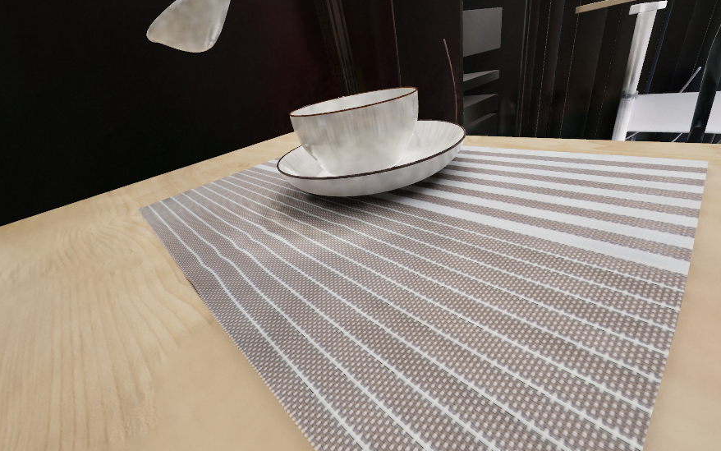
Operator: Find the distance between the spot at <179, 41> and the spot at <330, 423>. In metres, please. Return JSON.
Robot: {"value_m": 0.18}
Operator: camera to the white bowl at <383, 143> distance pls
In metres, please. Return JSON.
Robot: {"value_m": 0.23}
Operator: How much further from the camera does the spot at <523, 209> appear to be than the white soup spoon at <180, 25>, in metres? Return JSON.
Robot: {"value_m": 0.05}
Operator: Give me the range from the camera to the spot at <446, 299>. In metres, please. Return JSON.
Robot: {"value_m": 0.14}
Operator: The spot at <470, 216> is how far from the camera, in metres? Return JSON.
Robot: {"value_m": 0.20}
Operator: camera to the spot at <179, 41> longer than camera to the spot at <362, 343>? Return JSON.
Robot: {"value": true}
